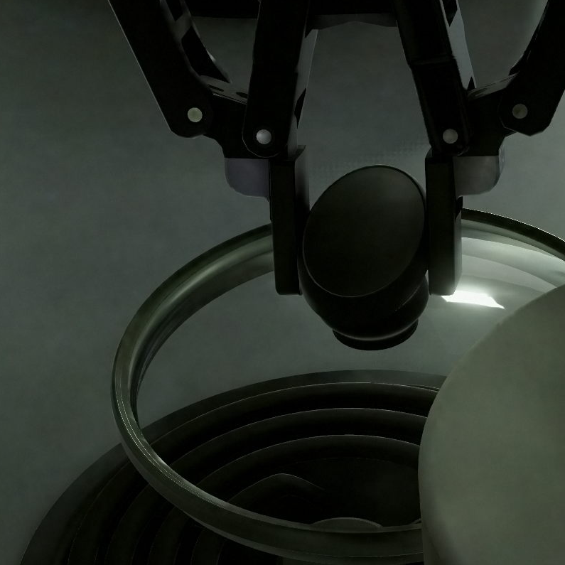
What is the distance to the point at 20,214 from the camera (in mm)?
871

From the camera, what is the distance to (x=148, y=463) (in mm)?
644

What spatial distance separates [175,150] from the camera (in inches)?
35.28

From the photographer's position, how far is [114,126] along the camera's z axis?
2.996 feet

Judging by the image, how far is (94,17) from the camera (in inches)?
38.57

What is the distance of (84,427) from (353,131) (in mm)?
183

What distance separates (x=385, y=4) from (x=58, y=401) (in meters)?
0.220

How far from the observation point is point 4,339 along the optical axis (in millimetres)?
813

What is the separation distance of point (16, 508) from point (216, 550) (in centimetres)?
7.6

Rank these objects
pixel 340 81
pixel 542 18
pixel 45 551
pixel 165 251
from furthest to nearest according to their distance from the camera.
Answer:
pixel 340 81, pixel 165 251, pixel 45 551, pixel 542 18

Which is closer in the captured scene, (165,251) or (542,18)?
(542,18)

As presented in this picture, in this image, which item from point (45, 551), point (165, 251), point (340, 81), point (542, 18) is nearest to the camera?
point (542, 18)

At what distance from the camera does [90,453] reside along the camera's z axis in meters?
0.762

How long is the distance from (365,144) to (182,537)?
0.225 meters

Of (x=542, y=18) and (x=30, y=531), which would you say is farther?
(x=30, y=531)

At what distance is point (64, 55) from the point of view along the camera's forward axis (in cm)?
95.8

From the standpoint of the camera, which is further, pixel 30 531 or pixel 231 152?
pixel 30 531

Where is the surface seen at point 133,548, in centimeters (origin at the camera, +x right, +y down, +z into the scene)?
(-4.3, 7.7, 70.6)

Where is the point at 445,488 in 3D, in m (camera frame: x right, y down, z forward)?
(0.020, 0.025, 0.293)

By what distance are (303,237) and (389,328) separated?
0.109ft

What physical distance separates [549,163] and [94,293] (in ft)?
0.558

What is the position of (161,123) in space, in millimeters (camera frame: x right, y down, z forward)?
(-45, -60, 912)

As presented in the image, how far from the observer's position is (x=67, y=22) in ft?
3.210
